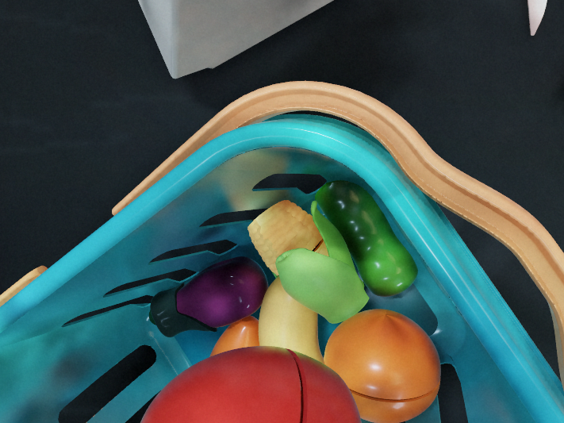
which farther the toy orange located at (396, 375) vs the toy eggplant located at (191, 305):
toy eggplant
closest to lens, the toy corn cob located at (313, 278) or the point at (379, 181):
point at (379, 181)
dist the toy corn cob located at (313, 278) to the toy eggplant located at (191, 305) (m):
0.083
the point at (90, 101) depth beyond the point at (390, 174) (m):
0.179
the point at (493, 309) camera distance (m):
0.145
